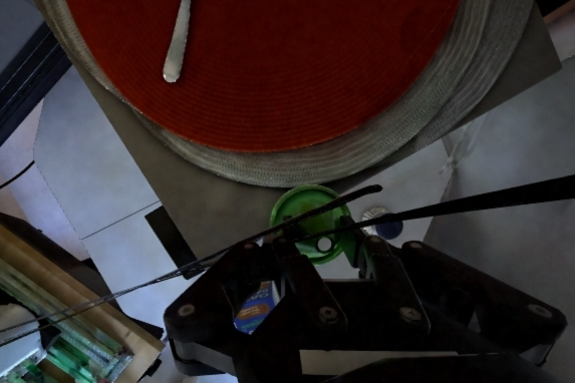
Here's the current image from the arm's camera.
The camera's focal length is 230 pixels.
[INFO] Euclidean distance to the grey place mat at x=478, y=80 from fingertips: 231 mm
[INFO] the red place mat at x=412, y=38 gripper-relative location: 93 mm right / 144 mm up / 96 mm forward
[INFO] claw tip to the spoon distance: 202 mm
